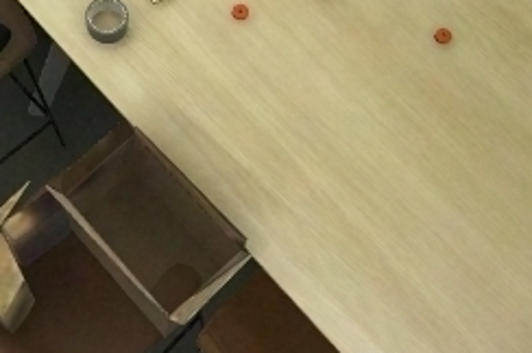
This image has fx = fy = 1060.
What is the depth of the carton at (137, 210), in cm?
228.1
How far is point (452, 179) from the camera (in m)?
2.27
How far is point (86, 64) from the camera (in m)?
2.33
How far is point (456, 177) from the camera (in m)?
2.27
